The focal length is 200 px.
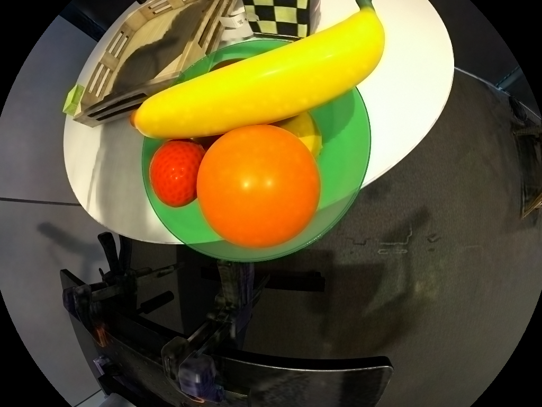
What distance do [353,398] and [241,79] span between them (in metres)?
0.29

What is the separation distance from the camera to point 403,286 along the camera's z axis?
0.80m

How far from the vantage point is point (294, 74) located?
70mm

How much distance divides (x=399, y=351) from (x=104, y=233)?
1.44 m

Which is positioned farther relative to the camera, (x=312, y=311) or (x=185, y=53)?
(x=312, y=311)

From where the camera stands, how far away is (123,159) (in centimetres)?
22.7

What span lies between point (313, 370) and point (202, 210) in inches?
6.88

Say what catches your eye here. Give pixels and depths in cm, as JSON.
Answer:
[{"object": "yellow banana", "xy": [236, 90], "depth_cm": 7.4}, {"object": "orange fruit", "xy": [279, 201], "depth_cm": 8.1}]

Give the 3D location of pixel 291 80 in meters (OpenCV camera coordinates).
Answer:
(0.009, -0.052, 0.072)

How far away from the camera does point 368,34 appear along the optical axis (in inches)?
2.49

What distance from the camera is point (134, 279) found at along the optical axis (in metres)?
0.26

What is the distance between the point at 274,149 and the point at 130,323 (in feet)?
0.90

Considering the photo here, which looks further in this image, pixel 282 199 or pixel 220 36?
pixel 220 36

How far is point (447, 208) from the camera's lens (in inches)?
30.20

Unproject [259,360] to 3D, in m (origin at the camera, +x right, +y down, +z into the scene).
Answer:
(-0.012, 0.154, 0.149)

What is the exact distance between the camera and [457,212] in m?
0.75

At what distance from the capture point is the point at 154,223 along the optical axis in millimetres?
209
